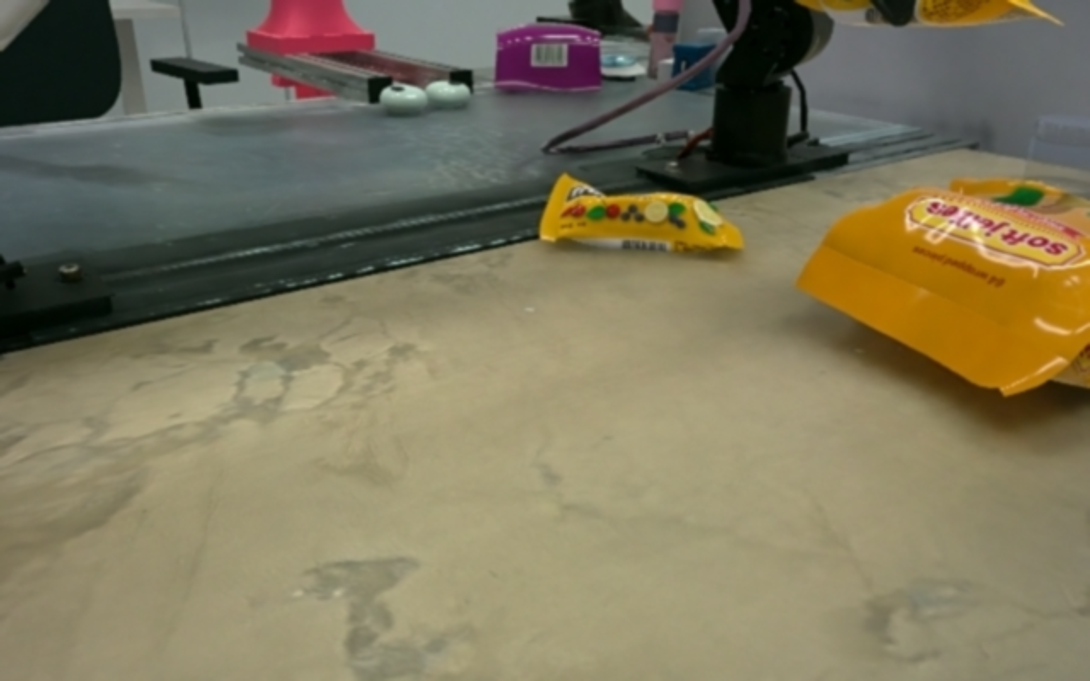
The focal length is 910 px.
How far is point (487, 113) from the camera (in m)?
1.004
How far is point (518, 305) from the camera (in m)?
0.488
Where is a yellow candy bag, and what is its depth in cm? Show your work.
Position in the image: (670, 234)
Edges: (547, 206), (737, 228)
Apparent size = √((737 - 547)² + (228 - 206)²) = 191 px
Physical size ≈ 12.1 cm
Depth = focal length × physical size / apparent size = 910 × 12.1 / 191 = 57.6 cm
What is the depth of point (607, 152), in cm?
82.7
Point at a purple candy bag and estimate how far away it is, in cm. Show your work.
Position in the image: (567, 53)
Edges: (496, 56), (599, 56)
Apparent size = 599 - 496 = 103 px
Physical size ≈ 12.8 cm
Depth = focal length × physical size / apparent size = 910 × 12.8 / 103 = 113.1 cm
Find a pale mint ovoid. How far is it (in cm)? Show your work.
Position in the image: (409, 96)
Edges: (380, 98), (427, 98)
Apparent size = 427 - 380 = 47 px
Physical size ≈ 5.0 cm
Depth = focal length × physical size / apparent size = 910 × 5.0 / 47 = 96.8 cm
